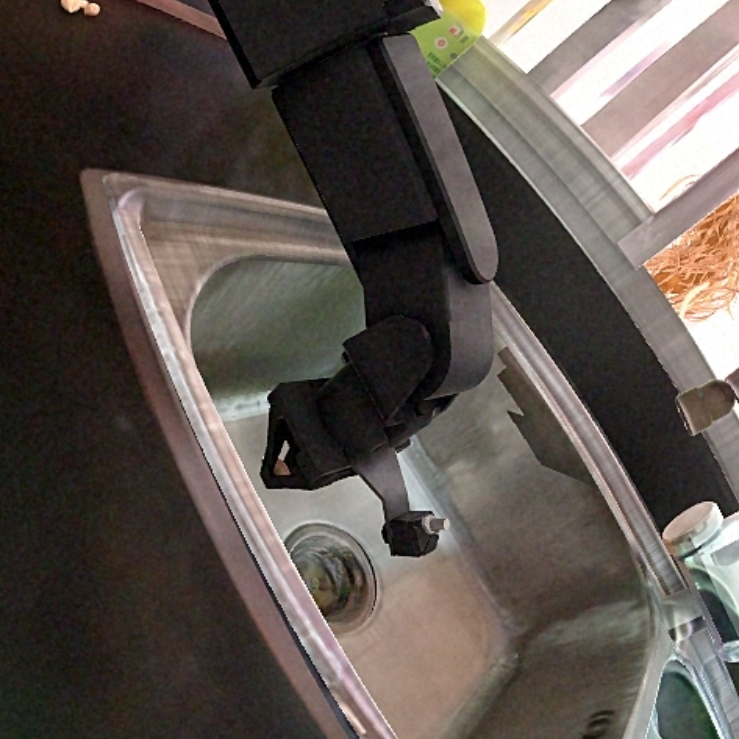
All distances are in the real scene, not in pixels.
How much distance lies between pixel (541, 511) and pixel (397, 539), point to point?
around 23.6 cm
In the actual world, pixel (505, 381) is how far from pixel (299, 644)?
around 39.3 cm
Given pixel (397, 539) and pixel (541, 511), return the one farther from the camera.
pixel (541, 511)
What's the range from the camera to pixel (332, 569)?
around 45.9 cm
